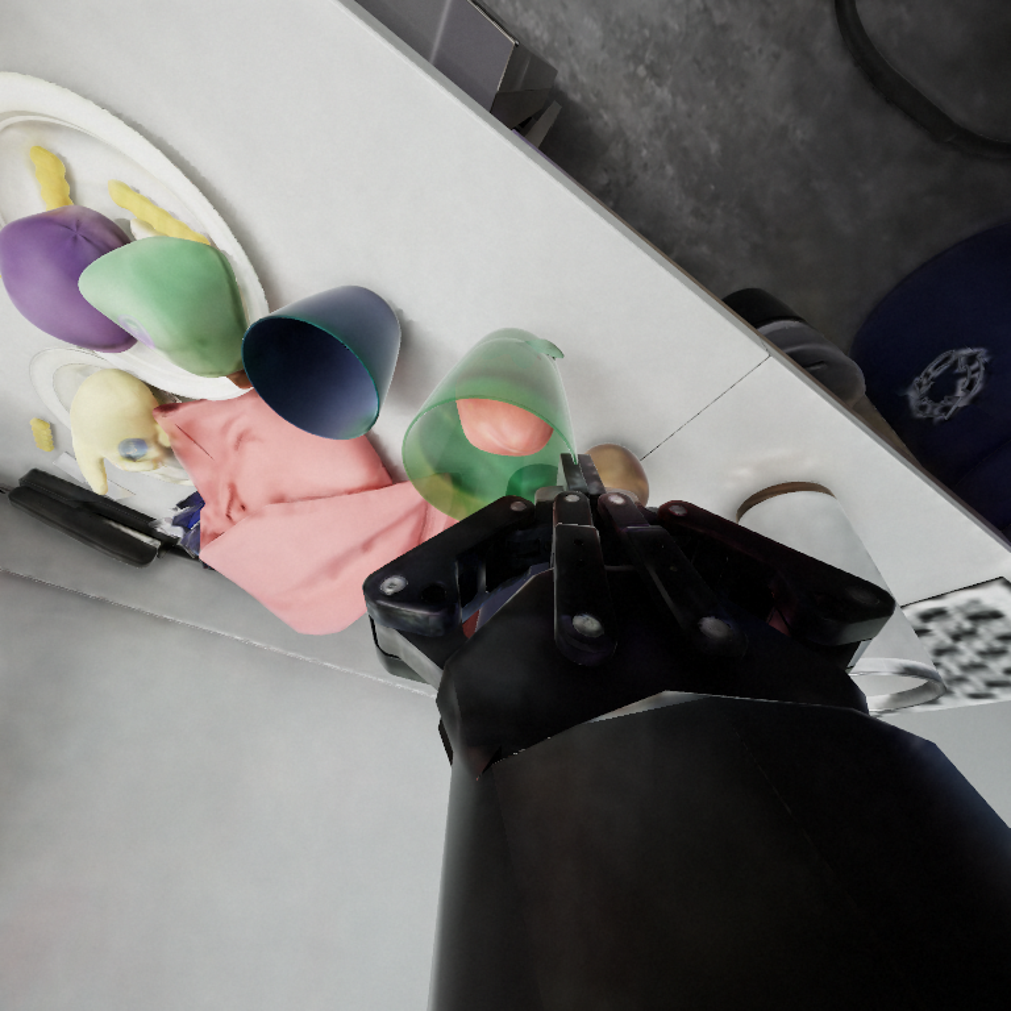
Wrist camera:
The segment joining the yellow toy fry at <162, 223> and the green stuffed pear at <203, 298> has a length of 7 centimeters.
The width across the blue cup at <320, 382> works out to 9 centimeters.
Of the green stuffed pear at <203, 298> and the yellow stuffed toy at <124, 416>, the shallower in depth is the green stuffed pear.
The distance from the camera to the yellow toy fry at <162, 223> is 23 centimeters.
